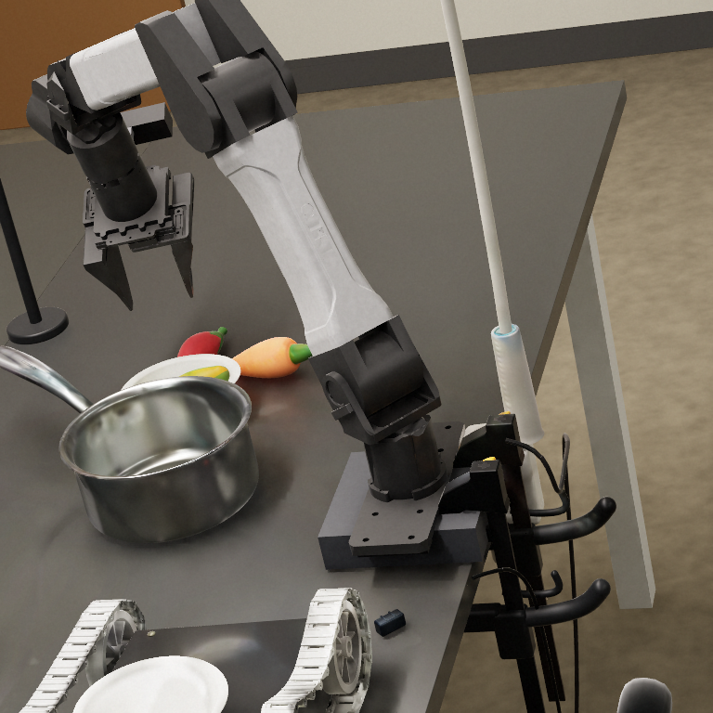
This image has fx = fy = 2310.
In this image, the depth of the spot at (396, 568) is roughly 7 feet.
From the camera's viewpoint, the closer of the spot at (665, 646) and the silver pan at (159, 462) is the silver pan at (159, 462).
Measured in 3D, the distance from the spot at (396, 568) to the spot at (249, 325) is 2 feet.
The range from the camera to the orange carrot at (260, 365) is 8 feet.
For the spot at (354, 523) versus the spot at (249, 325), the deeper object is the spot at (249, 325).
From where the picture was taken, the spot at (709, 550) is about 11 feet away.
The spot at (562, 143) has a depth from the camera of 9 feet.
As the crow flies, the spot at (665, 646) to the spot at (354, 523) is 4 feet.
